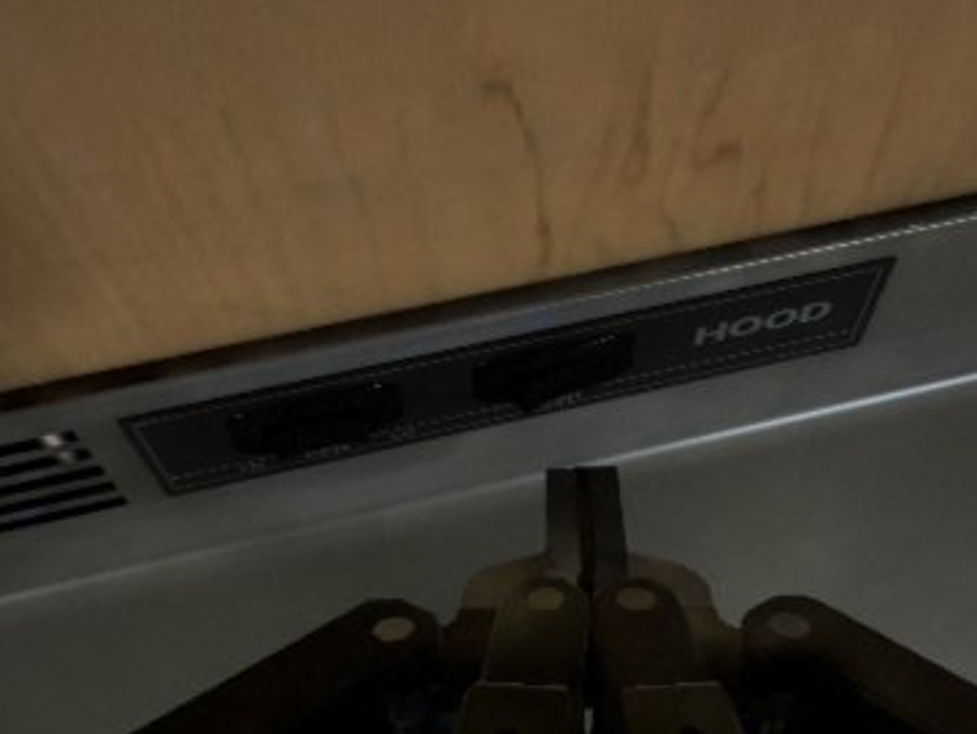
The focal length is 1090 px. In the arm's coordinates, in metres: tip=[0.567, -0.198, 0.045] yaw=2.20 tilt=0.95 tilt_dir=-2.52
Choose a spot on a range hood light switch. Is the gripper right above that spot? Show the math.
Range hood light switch: at (539, 388)
Going straight down, the gripper lands at: (574, 632)
Error right in the image ~ -0.008 m
Error up in the image ~ 0.027 m
Image right, in the arm's axes = (cos(yaw), sin(yaw)) = (cos(2.20), sin(2.20)) = (-0.589, 0.808)
Image up, in the arm's axes = (-sin(yaw), cos(yaw)) = (-0.808, -0.589)
Move = error right * image right + error up * image up = -0.008 * (-0.589, 0.808) + 0.027 * (-0.808, -0.589) = (-0.017, -0.022) m
New position = tip + move = (0.567, -0.198) + (-0.017, -0.022) = (0.550, -0.220) m
Length of the move = sqrt((-0.017)**2 + (-0.022)**2) = 0.028 m
Lined up (within 0.02 m)? 0.028 >= 0.02, so no
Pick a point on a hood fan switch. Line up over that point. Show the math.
Hood fan switch: at (296, 442)
Going straight down, the gripper lands at: (574, 632)
Error right in the image ~ -0.052 m
Error up in the image ~ 0.017 m
Image right, in the arm's axes = (cos(yaw), sin(yaw)) = (cos(2.20), sin(2.20)) = (-0.589, 0.808)
Image up, in the arm's axes = (-sin(yaw), cos(yaw)) = (-0.808, -0.589)
Move = error right * image right + error up * image up = -0.052 * (-0.589, 0.808) + 0.017 * (-0.808, -0.589) = (0.017, -0.052) m
New position = tip + move = (0.567, -0.198) + (0.017, -0.052) = (0.584, -0.250) m
Length of the move = sqrt(0.017**2 + (-0.052)**2) = 0.055 m
Lined up already (within 0.02 m)? 0.055 >= 0.02, so no
